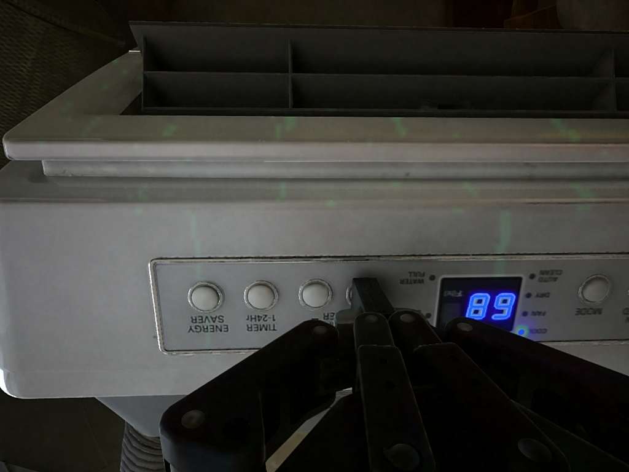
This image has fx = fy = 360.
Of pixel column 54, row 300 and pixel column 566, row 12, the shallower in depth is pixel column 54, row 300.
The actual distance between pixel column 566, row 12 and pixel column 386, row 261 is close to 53.5 centimetres.
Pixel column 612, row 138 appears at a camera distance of 17.0 centimetres.
